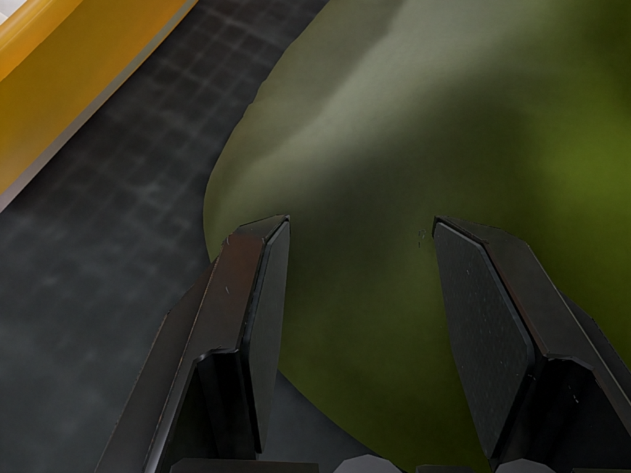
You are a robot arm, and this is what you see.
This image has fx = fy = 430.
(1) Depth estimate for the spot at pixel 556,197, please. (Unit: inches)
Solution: Around 4.7 inches.
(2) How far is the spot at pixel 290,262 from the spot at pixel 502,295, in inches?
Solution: Just about 2.6 inches.
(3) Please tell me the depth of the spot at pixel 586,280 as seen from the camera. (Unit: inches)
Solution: It's about 4.5 inches away.
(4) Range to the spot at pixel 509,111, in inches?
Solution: Approximately 5.1 inches.
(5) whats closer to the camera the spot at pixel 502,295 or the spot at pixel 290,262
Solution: Looks like the spot at pixel 502,295.
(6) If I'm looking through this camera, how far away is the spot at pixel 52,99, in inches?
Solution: 5.4 inches.
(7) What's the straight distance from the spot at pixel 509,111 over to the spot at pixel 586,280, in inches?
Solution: About 2.1 inches, straight-line.
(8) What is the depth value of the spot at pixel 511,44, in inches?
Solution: Around 5.8 inches.
